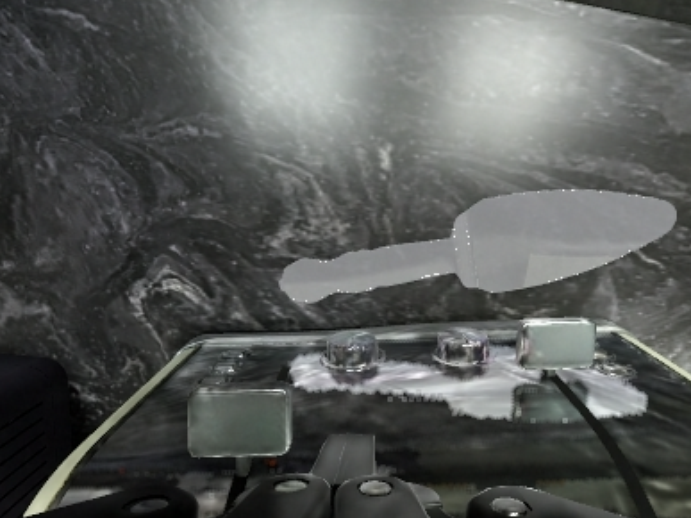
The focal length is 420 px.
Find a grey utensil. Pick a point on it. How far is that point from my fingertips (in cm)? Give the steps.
Where the fingertips would meet: at (350, 474), depth ≈ 10.5 cm
Grey utensil: at (545, 254), depth ≈ 25.4 cm
Ahead = object depth - fingertip depth = 25.4 - 10.5 = 14.9 cm
Right of the fingertips ≈ 10.9 cm
Down from the fingertips ≈ -6.6 cm
Distance = sqrt(ahead^2 + right^2 + down^2) = sqrt(14.9^2 + 10.9^2 + (-6.6)^2) = 19.6 cm
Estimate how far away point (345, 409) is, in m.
0.168
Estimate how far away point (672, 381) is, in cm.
18.3
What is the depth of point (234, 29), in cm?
23.4
